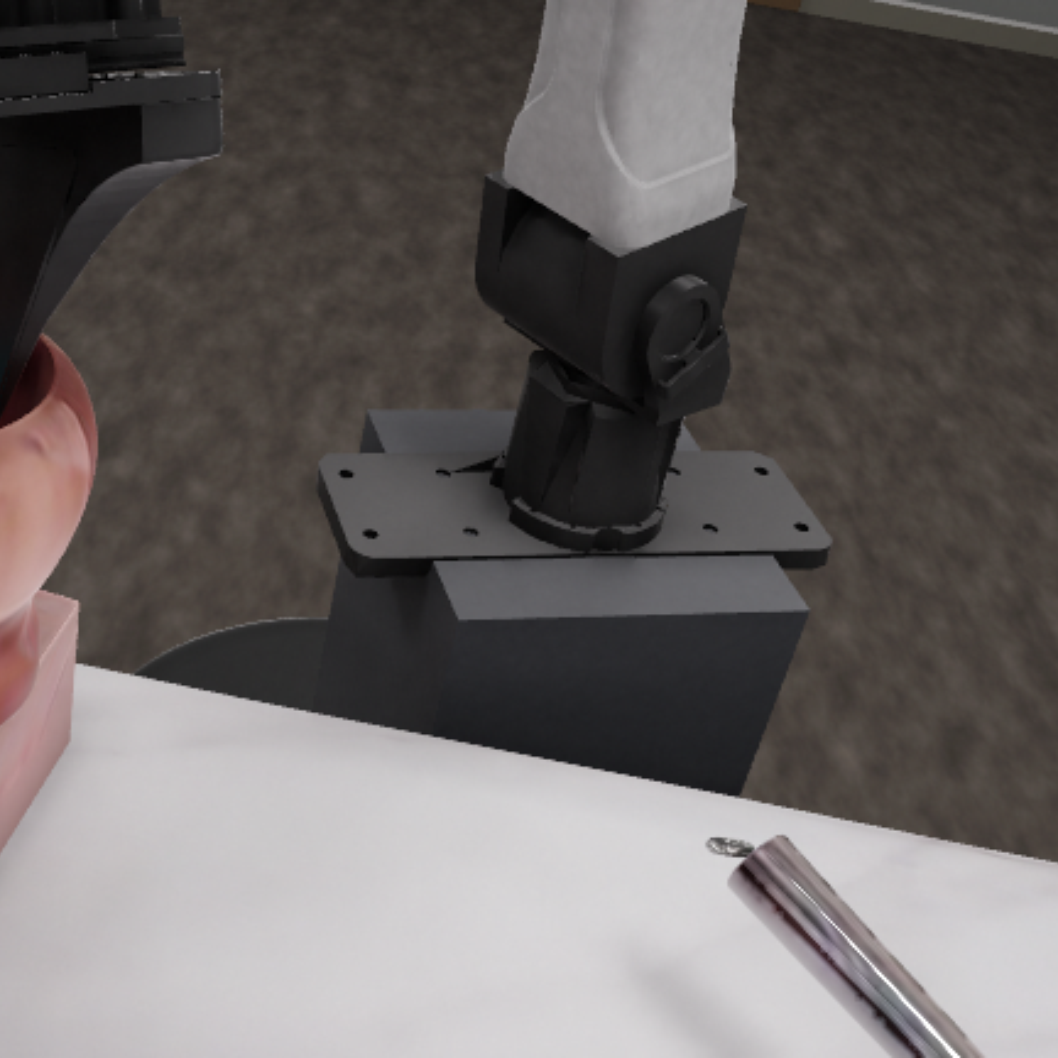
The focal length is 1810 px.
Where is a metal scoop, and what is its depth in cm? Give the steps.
Location: (780, 870)
Edge pixels: (814, 979), (869, 928)
Span in the image = sqrt((869 - 814)^2 + (979 - 928)^2) = 75 px
Real span ≈ 1.9 cm
Depth = focal length * real span / span in the image = 1810 * 1.9 / 75 = 45.9 cm
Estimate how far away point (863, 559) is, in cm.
203.1
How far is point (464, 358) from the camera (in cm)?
228.1
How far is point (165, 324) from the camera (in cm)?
224.9
